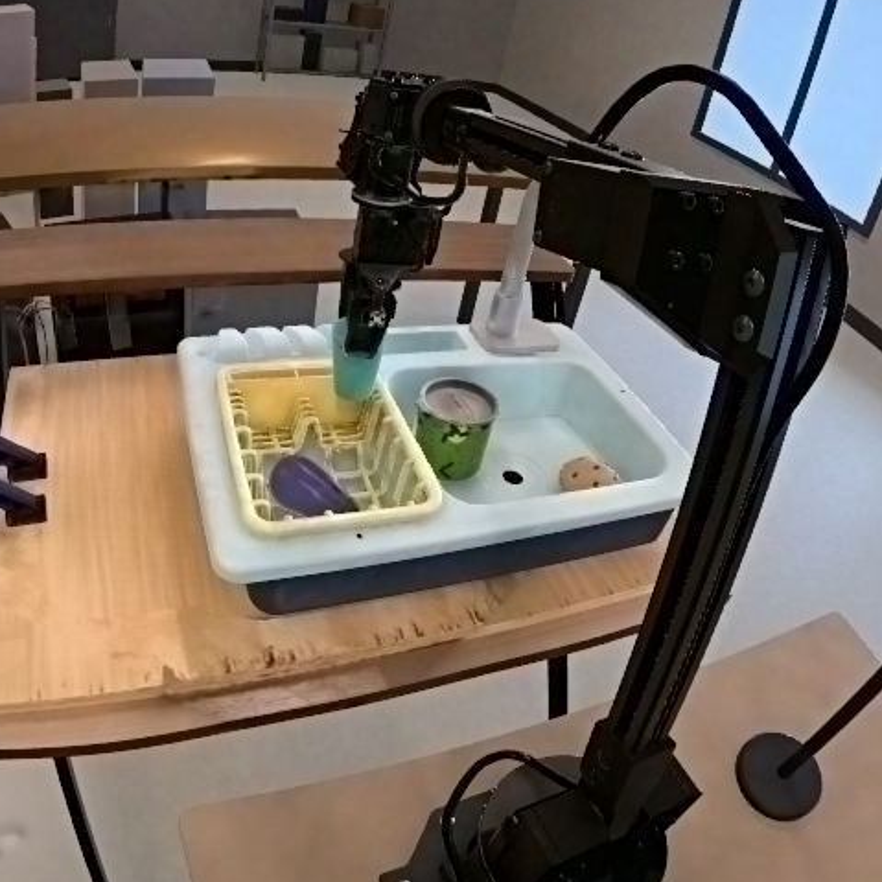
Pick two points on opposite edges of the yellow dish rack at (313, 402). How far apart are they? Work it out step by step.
True size ≈ 13.2 cm
Opposite edges: (226, 454), (408, 431)
Apparent size = √((408 − 226)² + (454 − 431)²) = 183 px
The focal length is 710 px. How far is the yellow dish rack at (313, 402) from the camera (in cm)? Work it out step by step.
Distance = focal length × true size / apparent size = 710 × 13.2 / 183 = 51.2 cm
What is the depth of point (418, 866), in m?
0.36
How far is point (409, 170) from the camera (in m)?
0.43
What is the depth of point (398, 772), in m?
0.42
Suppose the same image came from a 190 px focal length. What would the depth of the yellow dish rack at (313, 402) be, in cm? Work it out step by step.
Distance = focal length × true size / apparent size = 190 × 13.2 / 183 = 13.7 cm
